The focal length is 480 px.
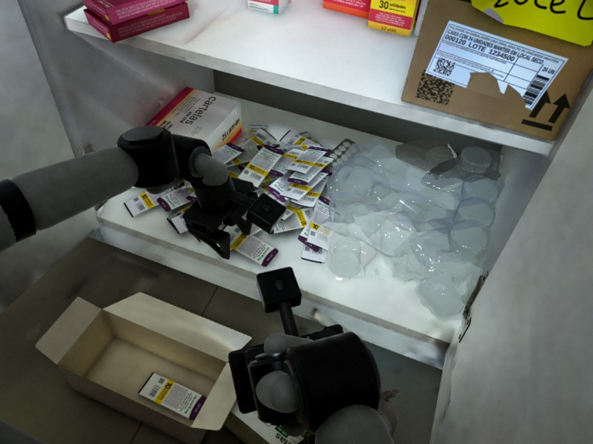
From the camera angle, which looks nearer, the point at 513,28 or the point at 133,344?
the point at 513,28

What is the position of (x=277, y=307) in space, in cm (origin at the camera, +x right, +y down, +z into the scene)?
(-2.0, 9.2, 52.2)

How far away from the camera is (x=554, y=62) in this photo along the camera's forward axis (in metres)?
0.463

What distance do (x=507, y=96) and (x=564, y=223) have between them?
0.191 m

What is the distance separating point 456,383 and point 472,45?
37.9 cm

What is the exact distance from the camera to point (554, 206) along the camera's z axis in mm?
399

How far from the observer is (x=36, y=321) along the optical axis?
0.862m

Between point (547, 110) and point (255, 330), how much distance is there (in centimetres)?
58.6

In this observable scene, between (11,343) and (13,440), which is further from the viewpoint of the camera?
(11,343)

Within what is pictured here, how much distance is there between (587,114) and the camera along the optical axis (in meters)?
0.386

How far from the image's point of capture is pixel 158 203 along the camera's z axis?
2.836ft

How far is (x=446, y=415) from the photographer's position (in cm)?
57.6

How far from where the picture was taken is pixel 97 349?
80.8cm

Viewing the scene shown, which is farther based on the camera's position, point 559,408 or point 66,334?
point 66,334

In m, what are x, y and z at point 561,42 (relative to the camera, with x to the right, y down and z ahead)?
(0.246, -0.167, 0.450)

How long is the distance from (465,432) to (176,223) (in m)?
0.553

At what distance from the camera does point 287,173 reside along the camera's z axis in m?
0.870
